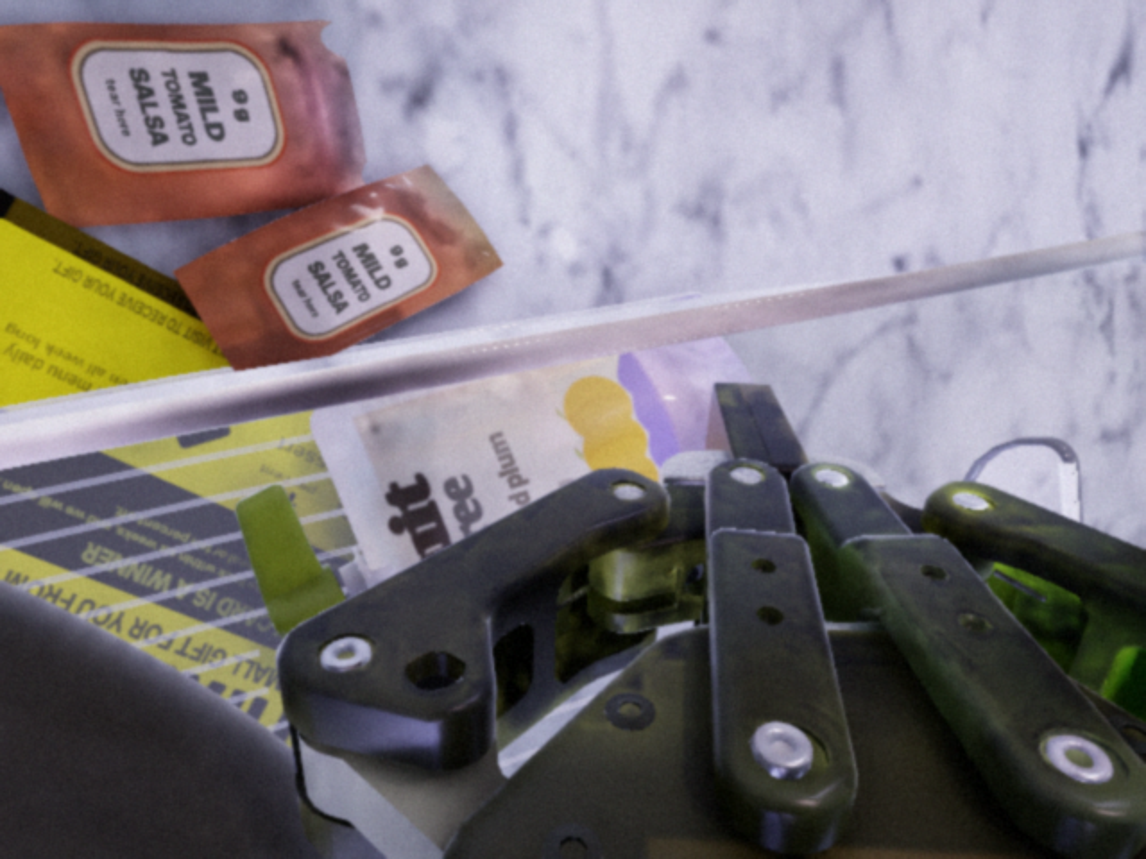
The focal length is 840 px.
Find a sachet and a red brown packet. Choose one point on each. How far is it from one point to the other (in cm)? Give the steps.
Sachet: pixel (439, 251), depth: about 20.2 cm
Red brown packet: pixel (176, 145), depth: about 18.0 cm
Offset across the image: about 5.6 cm
Depth offset = 20.2 - 18.0 = 2.2 cm
Distance = sqrt(offset across the image^2 + depth offset^2) = sqrt(5.6^2 + 2.2^2) = 6.0 cm
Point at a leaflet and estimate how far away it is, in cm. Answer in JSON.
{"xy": [117, 265], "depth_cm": 18.3}
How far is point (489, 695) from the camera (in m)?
0.084
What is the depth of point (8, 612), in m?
0.100
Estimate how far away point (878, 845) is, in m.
0.071
